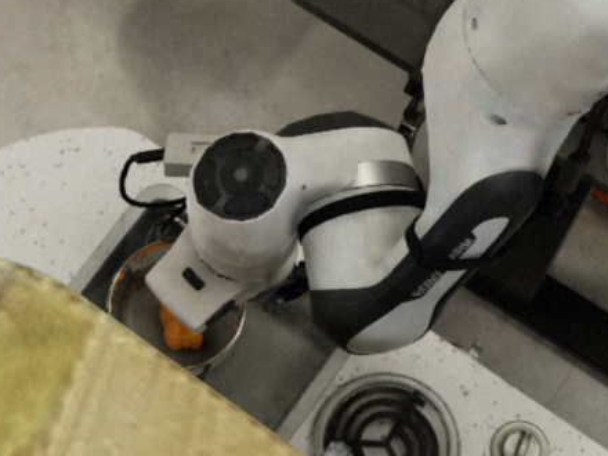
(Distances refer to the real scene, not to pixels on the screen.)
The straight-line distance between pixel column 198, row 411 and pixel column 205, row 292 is 0.26 metres.
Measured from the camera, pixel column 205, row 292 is 1.31 metres away.
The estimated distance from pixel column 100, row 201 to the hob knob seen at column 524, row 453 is 0.46 metres.
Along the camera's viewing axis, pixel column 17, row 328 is 1.08 metres out.
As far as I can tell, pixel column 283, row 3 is 2.24 metres from the camera.
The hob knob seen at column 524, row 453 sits 1.46 metres from the camera.
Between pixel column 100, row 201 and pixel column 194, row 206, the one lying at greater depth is pixel column 100, row 201.
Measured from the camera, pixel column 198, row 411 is 1.06 metres away.
